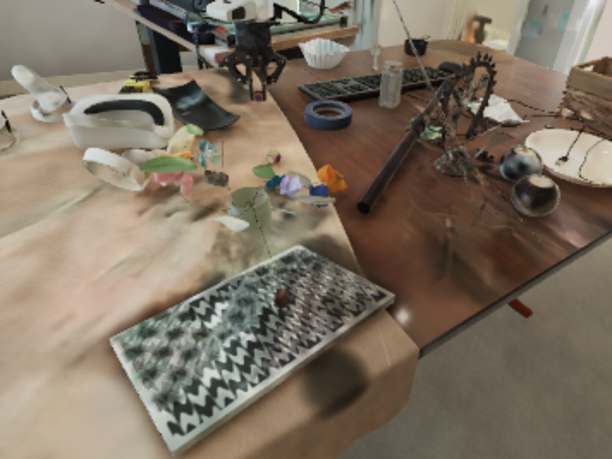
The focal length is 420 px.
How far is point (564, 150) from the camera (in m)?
0.918
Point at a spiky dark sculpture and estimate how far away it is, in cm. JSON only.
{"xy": [458, 98], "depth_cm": 74.9}
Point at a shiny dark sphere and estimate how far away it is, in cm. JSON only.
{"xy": [520, 160], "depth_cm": 77.5}
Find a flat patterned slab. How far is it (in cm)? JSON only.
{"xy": [201, 384], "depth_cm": 42.1}
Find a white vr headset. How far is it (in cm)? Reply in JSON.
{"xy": [98, 121], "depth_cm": 67.9}
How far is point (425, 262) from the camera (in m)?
0.614
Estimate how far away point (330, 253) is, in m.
0.606
